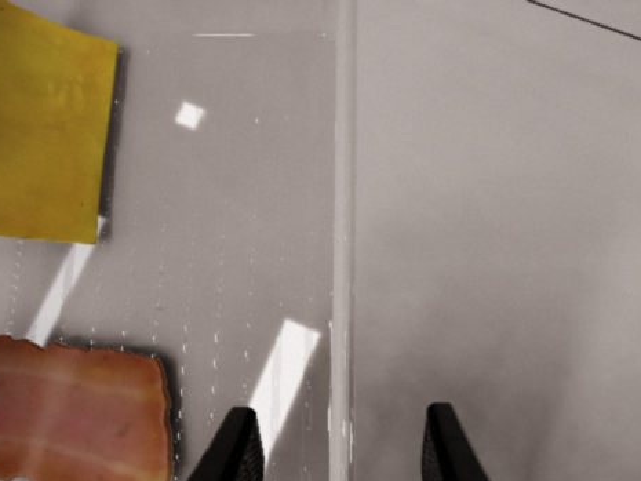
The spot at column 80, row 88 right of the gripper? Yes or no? No.
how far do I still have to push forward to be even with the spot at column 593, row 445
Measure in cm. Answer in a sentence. The remaining forward travel before the fingers are even with the spot at column 593, row 445 is 2.3cm.
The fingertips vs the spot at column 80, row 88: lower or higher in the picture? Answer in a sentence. The fingertips are lower in the picture.
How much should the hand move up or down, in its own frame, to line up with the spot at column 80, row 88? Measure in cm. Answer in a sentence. The up/down move of the end effector in its own frame that lines it up with the spot at column 80, row 88 is 6.3cm up.
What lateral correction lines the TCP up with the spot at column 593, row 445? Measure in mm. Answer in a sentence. Taken left-right from the claw, the spot at column 593, row 445 is located 85mm right.
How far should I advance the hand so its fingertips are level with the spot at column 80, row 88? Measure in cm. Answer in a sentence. Ignoring sideways offset, the spot at column 80, row 88 is ahead of the fingertips along the tool axis by 9.8cm.
